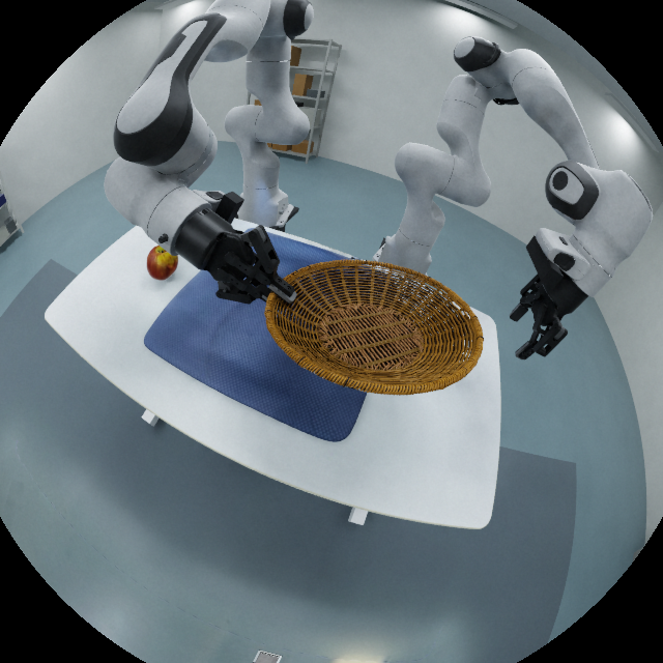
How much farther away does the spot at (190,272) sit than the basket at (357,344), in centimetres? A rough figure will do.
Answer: The spot at (190,272) is 19 cm farther back.
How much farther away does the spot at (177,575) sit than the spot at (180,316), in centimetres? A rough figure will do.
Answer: The spot at (177,575) is 15 cm farther back.
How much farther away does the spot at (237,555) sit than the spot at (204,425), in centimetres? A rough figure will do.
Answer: The spot at (237,555) is 38 cm farther back.
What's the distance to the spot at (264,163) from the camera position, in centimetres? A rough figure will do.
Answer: The camera is 61 cm from the spot at (264,163).
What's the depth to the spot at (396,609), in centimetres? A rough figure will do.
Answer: About 66 cm from the camera.
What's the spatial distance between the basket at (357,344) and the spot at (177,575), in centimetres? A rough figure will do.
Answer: Around 122 cm.
